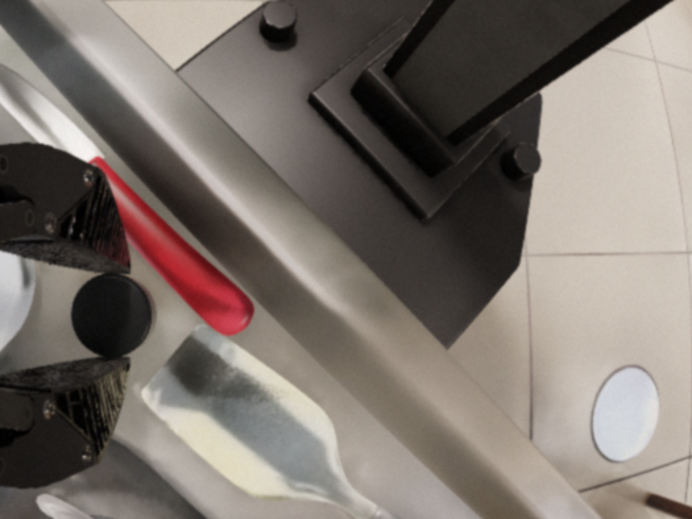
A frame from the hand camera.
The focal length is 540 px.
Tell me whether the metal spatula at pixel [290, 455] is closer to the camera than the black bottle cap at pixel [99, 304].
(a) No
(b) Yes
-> a
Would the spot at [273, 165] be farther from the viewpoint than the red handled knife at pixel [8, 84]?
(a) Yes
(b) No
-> a
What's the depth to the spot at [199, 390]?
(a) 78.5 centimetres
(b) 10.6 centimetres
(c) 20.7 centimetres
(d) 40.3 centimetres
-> c
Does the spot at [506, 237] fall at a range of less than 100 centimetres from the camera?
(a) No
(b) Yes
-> b
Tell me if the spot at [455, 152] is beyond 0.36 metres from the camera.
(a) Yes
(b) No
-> a
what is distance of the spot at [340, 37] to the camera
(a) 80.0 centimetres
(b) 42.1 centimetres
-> a
